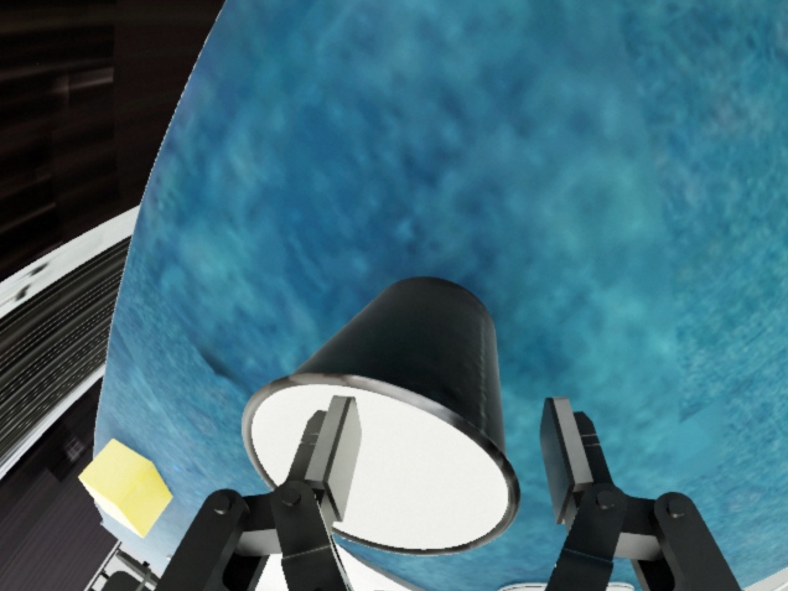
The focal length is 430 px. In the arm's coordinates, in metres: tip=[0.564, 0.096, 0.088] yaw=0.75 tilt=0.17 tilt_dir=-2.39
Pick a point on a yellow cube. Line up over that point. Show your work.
Yellow cube: at (113, 478)
Spot straight below the gripper: (472, 328)
Error right in the picture ≈ -0.367 m
Error up in the picture ≈ -0.238 m
Picture right, in the arm's axes = (cos(yaw), sin(yaw)) = (cos(0.75), sin(0.75)) = (0.732, 0.682)
Picture up, in the arm's axes = (-sin(yaw), cos(yaw)) = (-0.682, 0.732)
Move = error right × picture right + error up × picture up = -0.367 × (0.732, 0.682) + (-0.238) × (-0.682, 0.732) = (-0.106, -0.425) m
New position = tip + move = (0.564, 0.096) + (-0.106, -0.425) = (0.458, -0.329) m
Distance to move = √((-0.106)² + (-0.425)²) = 0.438 m
Already lined up (within 0.02 m)? 0.438 ≥ 0.02, so no
